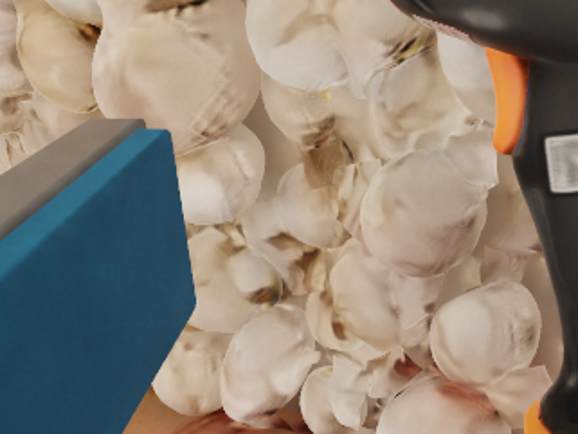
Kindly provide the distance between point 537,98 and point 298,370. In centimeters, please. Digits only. 20.4
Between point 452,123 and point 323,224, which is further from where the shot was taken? point 323,224
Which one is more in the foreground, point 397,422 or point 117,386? point 117,386
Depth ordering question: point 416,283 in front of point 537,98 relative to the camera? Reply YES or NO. NO
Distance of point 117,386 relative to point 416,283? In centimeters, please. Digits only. 24.9
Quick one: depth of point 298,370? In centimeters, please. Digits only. 36.3
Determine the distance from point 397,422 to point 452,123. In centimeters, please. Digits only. 13.0
